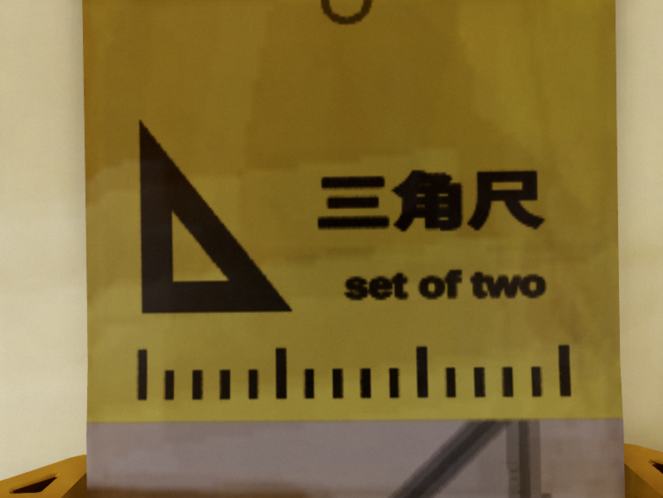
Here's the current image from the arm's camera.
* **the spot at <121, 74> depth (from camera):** 0.08 metres
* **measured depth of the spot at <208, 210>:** 0.08 metres
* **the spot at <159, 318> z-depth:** 0.08 metres
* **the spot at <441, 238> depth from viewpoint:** 0.08 metres
